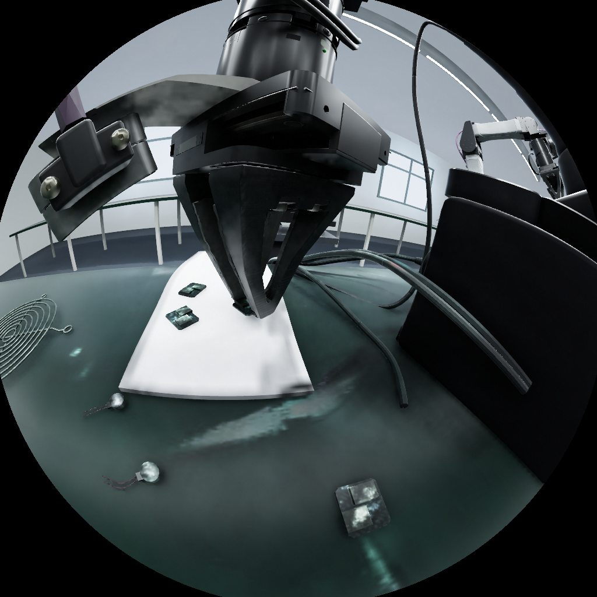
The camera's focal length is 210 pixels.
[request] What's nearer the camera in this picture, the circuit board at pixel (357,522) or point (303,245)?
[reply] the circuit board at pixel (357,522)
[request] Does point (109,394) appear closer to the camera than the motor at pixel (154,471) in this picture?
[reply] no
[request] In this picture, how far from the camera is point (258,214) in inches?
[reply] 2.6 inches
[request] Could you work out the distance between point (303,245) and the circuit board at pixel (357,522) in inches?
[reply] 4.6 inches
[request] How far is it from point (495,213) over to the motor at pixel (154,471) in inches?
[reply] 6.5 inches
[request] Between point (134,305) and point (283,444), what's the distance in inches?
[reply] 5.5 inches
[request] What's the range from the camera to point (283,444) in inches?
[reply] 2.6 inches
